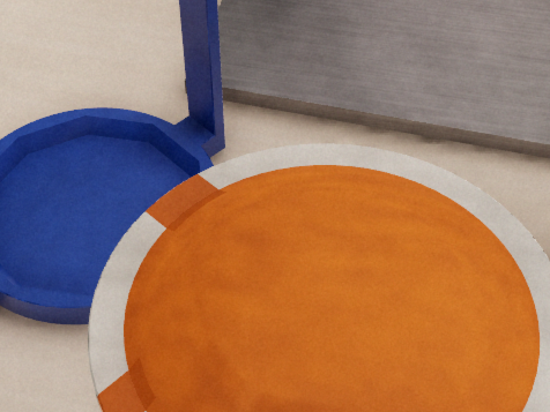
The 3D distance between the carrier at pixel [35, 179] and the full cup at pixel [463, 357] comes to 187mm.
Between the carrier at pixel [35, 179] and the full cup at pixel [463, 357], the nearer to the camera turns out to be the full cup.
Going straight from pixel [164, 139] to pixel [80, 371] covers 77mm.
Seen from the camera, pixel [80, 371] lies at a depth of 277mm.
The camera sees pixel [433, 224] at a depth of 175mm.
Along the camera's viewing axis, pixel [540, 380] is 161mm out.
In this image, the depth of pixel [527, 79] is roughly 338mm.
